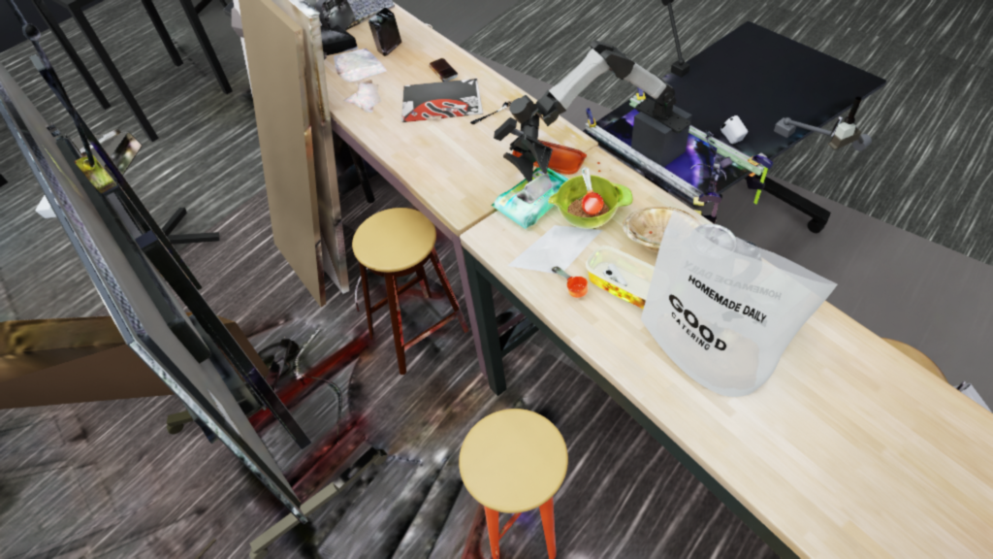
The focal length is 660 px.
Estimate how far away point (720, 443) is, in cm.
157.6
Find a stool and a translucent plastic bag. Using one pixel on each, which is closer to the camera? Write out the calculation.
Stool: at (410, 231), depth ≈ 250.4 cm
Translucent plastic bag: at (734, 287), depth ≈ 145.7 cm
Comparison: 145.7 < 250.4
Closer: translucent plastic bag
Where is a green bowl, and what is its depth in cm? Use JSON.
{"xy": [605, 190], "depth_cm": 205.4}
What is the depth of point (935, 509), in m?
1.444
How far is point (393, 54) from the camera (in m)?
2.697
